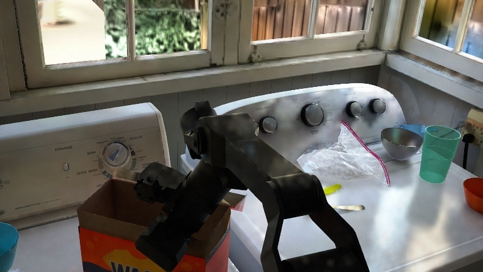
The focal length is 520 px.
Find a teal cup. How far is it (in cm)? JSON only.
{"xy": [440, 154], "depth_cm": 136.7}
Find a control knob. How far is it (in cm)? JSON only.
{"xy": [311, 112], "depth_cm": 148.2}
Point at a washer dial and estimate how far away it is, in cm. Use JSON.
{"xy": [115, 153], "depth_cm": 122.9}
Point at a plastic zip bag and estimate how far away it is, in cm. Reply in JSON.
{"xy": [346, 156], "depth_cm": 143.2}
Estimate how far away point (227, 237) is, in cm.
86.1
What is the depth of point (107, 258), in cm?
84.0
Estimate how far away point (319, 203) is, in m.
0.48
